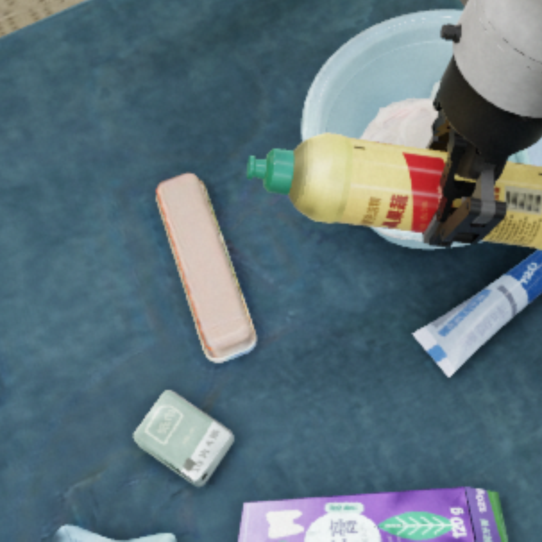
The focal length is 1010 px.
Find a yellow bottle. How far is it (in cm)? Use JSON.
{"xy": [358, 190], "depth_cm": 69.2}
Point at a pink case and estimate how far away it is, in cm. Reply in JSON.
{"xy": [179, 199], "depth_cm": 97.6}
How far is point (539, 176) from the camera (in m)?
0.73
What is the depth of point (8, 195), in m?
1.03
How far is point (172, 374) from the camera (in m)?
0.92
